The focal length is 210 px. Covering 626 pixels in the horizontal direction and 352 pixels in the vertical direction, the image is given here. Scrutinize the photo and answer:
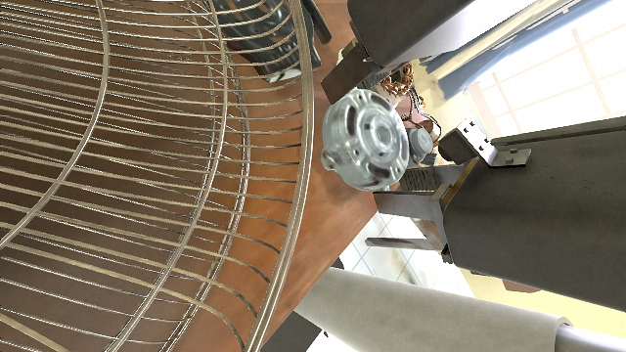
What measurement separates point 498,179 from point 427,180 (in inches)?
3.34

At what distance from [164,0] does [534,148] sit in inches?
10.24

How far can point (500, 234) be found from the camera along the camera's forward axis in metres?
0.10

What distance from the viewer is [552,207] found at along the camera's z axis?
0.10 meters

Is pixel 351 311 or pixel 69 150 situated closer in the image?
pixel 69 150

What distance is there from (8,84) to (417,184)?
0.28 m

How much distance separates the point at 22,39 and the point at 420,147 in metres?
0.36

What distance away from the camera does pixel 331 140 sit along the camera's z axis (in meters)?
0.20

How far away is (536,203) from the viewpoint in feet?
0.34

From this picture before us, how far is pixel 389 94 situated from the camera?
27.7 centimetres

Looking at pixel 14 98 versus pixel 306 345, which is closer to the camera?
pixel 14 98

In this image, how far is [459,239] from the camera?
0.12m

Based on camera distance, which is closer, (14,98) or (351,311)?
(14,98)

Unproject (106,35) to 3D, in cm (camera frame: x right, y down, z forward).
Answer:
(-10.7, -7.3, 11.1)

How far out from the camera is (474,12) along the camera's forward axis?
0.340 ft

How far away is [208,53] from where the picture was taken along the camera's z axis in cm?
13.1

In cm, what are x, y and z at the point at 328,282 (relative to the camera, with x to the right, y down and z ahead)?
(4.4, 30.7, 62.2)
